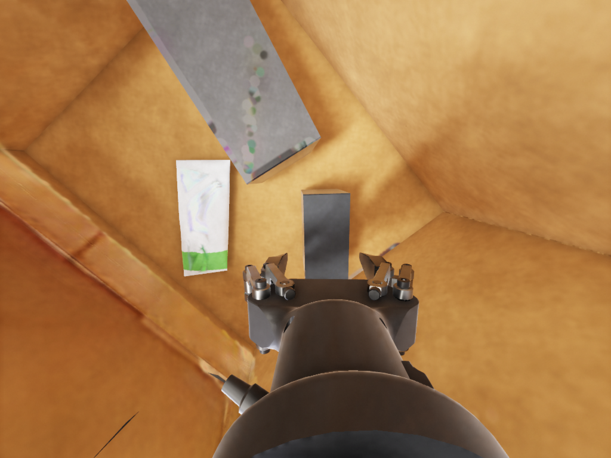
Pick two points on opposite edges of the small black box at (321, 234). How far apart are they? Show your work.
True span: about 5.2 cm
Endpoints: (301, 234), (349, 234)
Span in pixels = 349 - 301 = 48 px
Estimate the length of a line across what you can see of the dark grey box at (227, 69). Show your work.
True span: about 7.1 cm
Endpoints: (188, 95), (271, 42)
Span in pixels = sqrt((271 - 188)^2 + (95 - 42)^2) = 98 px
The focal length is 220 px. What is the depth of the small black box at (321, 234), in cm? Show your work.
Distance from the camera = focal length * true span / span in pixels = 220 * 5.2 / 48 = 23.8 cm
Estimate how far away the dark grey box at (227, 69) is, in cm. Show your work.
Distance from the camera = focal length * true span / span in pixels = 220 * 7.1 / 98 = 15.9 cm
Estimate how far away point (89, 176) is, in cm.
26.8
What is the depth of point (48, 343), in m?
0.16
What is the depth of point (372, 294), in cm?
11.7
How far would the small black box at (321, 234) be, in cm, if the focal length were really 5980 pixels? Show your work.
Distance from the camera = focal length * true span / span in pixels = 5980 * 5.2 / 48 = 647.8 cm
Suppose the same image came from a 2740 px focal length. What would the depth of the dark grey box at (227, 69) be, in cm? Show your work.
Distance from the camera = focal length * true span / span in pixels = 2740 * 7.1 / 98 = 198.5 cm
